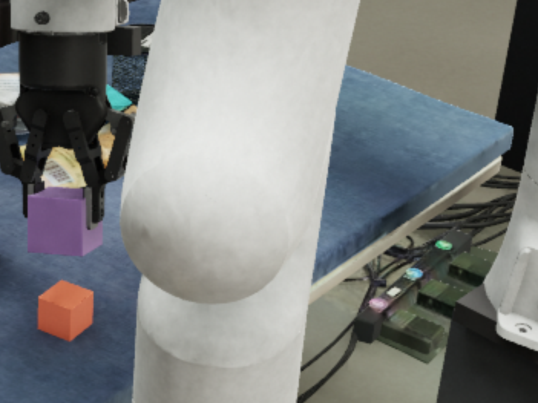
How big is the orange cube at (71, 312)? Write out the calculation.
Physical span ≈ 5.3 cm
Endpoints: (38, 300), (91, 320)
Span in the image = √((91 - 38)² + (320 - 300)²) = 57 px
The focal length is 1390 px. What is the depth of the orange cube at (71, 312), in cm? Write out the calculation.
Distance from the camera = focal length × physical span / span in the image = 1390 × 5.3 / 57 = 129.2 cm
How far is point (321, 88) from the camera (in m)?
0.77
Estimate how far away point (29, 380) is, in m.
1.19
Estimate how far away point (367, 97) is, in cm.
176.7
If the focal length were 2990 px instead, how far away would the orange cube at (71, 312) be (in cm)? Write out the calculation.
Distance from the camera = focal length × physical span / span in the image = 2990 × 5.3 / 57 = 278.0 cm
